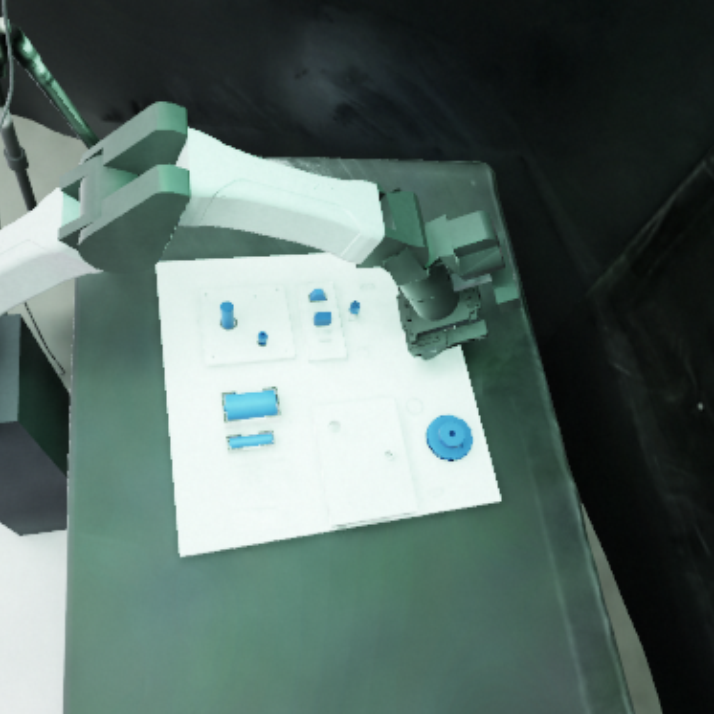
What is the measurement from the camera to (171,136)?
56.2 cm

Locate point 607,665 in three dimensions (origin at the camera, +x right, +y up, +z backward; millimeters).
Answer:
(299, -368, -760)

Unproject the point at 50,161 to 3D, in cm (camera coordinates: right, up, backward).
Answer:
(-78.9, 50.6, -188.1)

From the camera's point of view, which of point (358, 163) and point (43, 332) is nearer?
point (358, 163)

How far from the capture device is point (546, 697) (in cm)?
73.6

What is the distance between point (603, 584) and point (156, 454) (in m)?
1.196

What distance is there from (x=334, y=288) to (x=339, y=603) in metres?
0.409

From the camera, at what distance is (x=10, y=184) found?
6.011ft

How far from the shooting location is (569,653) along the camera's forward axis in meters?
0.761

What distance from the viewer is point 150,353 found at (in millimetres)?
866

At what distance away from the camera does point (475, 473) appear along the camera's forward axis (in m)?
0.841

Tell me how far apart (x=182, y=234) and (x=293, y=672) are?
577 mm

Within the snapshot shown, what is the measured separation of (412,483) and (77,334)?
0.448m

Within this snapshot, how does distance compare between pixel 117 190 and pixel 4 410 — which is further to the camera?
pixel 4 410

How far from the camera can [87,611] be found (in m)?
0.727

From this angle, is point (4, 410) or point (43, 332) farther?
point (43, 332)

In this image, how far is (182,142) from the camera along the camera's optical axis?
1.864ft

